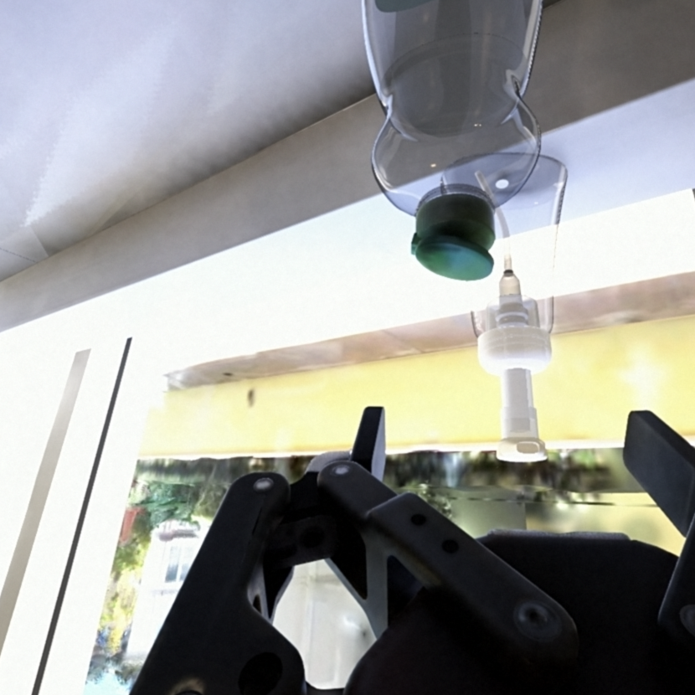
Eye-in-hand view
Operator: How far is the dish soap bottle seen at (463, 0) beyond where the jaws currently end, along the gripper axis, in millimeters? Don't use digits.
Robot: forty-two millimetres
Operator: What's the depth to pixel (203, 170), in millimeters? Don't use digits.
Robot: four hundred forty millimetres
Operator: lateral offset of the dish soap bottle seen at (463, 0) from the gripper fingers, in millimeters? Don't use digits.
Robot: left: fifteen millimetres
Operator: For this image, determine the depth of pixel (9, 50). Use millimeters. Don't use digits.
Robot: three hundred twenty-three millimetres
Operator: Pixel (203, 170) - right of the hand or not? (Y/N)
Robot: N
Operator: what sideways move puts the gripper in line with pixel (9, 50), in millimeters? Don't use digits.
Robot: left: three hundred forty-two millimetres
